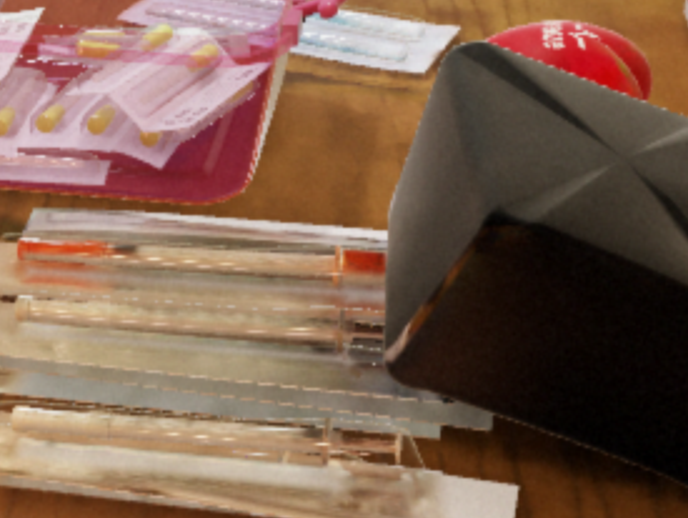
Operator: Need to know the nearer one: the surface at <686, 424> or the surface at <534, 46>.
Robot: the surface at <686, 424>
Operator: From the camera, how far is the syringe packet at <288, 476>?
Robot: approx. 458 mm
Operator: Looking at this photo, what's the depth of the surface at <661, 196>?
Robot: approx. 483 mm
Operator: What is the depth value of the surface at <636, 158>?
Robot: approx. 503 mm
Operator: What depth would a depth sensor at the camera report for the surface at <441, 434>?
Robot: approx. 498 mm
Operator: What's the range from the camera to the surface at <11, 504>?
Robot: approx. 462 mm
